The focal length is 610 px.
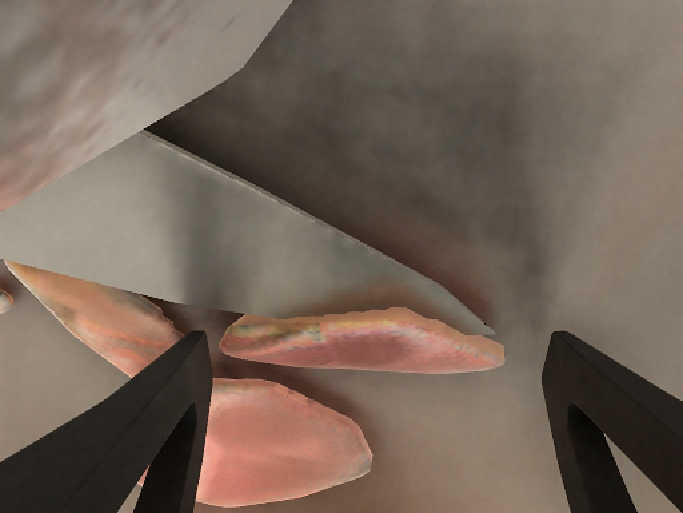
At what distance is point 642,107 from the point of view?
9.7 cm

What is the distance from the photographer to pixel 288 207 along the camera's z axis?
0.316 ft

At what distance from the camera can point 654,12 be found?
0.088m

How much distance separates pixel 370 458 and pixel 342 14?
112 millimetres

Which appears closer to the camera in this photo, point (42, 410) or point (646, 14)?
point (646, 14)

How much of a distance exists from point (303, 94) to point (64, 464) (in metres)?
0.061

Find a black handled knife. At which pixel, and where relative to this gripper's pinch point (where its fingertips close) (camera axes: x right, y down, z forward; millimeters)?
[151, 201], offset (-37, -29, -32)

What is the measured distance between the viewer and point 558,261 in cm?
11.9

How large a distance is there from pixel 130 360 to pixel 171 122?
5.8 cm

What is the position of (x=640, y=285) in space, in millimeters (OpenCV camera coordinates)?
(61, 6, 124)

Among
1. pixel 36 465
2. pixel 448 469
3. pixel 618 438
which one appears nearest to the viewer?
pixel 36 465

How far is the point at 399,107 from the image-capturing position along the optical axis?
0.319 ft

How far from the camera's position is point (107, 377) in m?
0.142

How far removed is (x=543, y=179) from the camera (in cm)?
10.6

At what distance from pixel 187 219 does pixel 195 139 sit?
0.014 meters

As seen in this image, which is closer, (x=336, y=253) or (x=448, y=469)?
(x=336, y=253)

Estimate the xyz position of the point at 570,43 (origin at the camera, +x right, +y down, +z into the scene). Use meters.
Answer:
(0.034, -0.032, 0.090)

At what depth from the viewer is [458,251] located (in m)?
0.117
